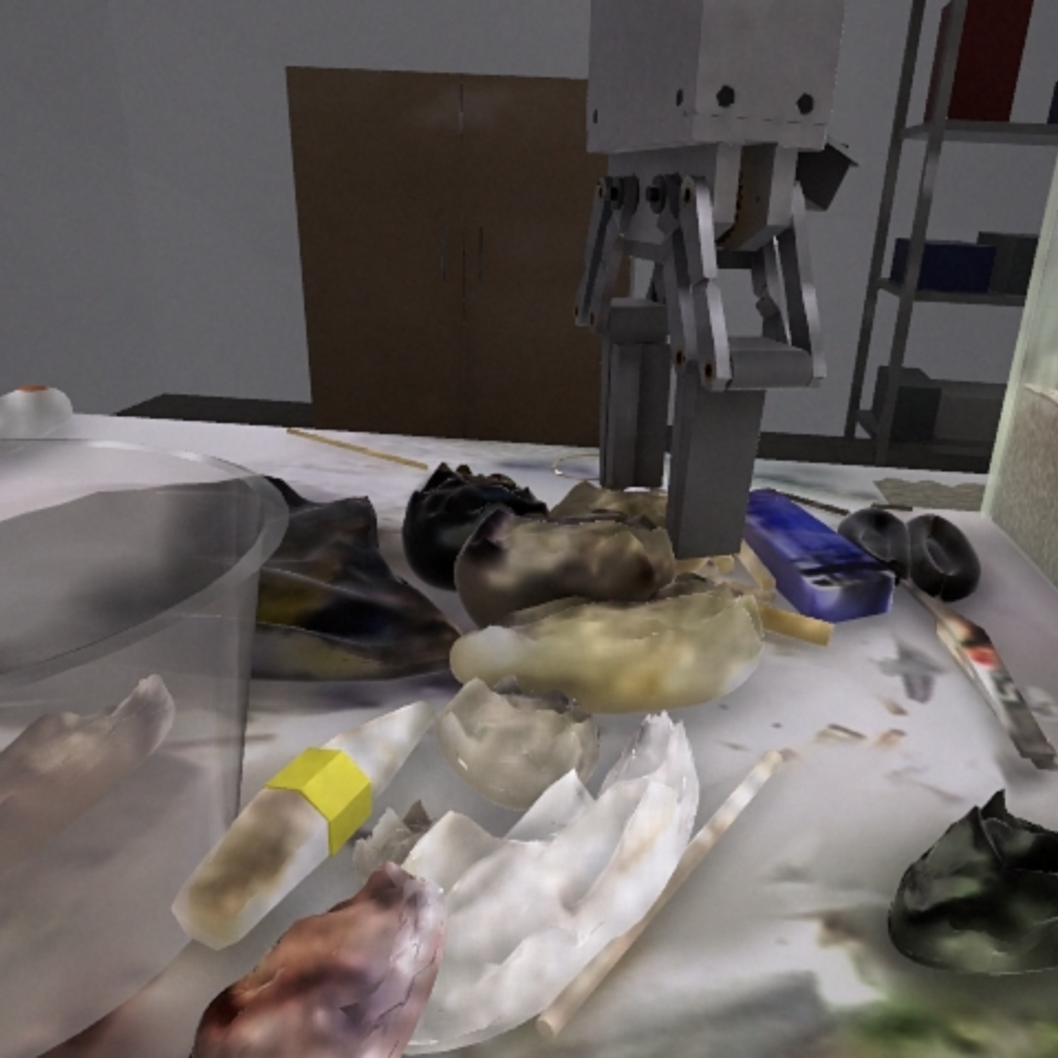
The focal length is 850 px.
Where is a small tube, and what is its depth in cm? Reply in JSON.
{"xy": [261, 865], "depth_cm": 15.2}
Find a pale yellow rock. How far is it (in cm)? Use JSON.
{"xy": [675, 649], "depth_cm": 21.3}
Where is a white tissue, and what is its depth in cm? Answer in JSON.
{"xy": [516, 962], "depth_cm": 13.9}
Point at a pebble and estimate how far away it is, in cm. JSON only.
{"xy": [516, 757], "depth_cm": 18.1}
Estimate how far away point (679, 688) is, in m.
0.215
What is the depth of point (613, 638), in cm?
21.4
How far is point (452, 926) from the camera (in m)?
0.147
